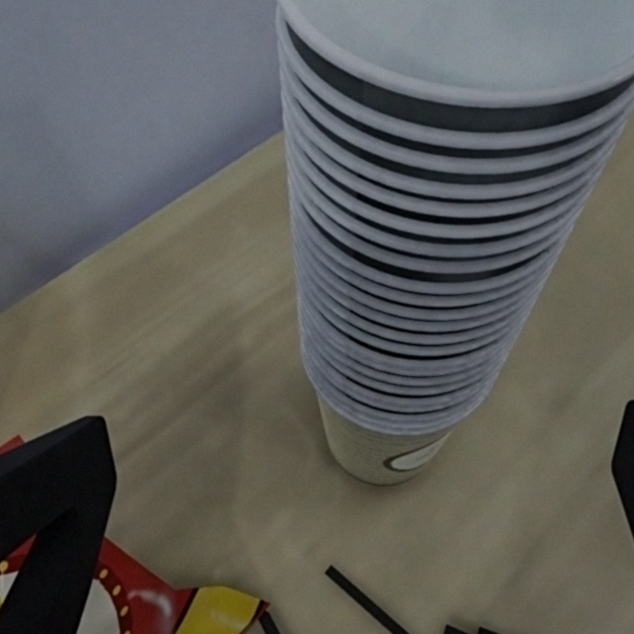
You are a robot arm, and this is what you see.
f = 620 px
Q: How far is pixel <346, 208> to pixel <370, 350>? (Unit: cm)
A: 5.1 centimetres
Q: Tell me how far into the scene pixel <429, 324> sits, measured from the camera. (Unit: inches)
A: 5.9 inches
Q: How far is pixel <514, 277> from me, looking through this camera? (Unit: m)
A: 0.137 metres
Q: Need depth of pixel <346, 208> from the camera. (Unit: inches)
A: 5.0 inches
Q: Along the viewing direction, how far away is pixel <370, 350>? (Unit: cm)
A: 16.7 centimetres
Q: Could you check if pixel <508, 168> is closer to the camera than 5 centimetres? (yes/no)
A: no
